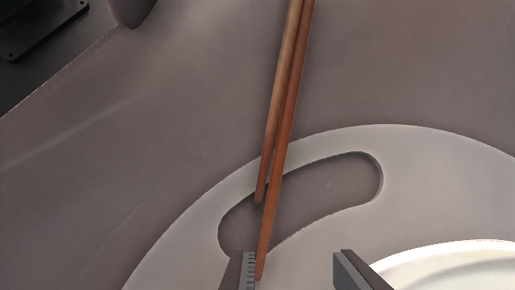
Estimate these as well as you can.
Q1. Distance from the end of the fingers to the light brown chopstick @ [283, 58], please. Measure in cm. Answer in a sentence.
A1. The straight-line distance between the gripper tips and the light brown chopstick @ [283, 58] is 11.7cm.

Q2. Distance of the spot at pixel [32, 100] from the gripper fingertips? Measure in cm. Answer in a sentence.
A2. The spot at pixel [32, 100] lies roughly 14.9cm from the fingertips.

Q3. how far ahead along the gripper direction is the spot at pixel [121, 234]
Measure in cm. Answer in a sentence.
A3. The fingertips would draw even with the spot at pixel [121, 234] after a forward move of 4.8cm.

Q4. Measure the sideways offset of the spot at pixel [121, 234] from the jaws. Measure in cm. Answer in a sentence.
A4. The left-right offset of the spot at pixel [121, 234] with respect to the end effector is 7.7cm left.

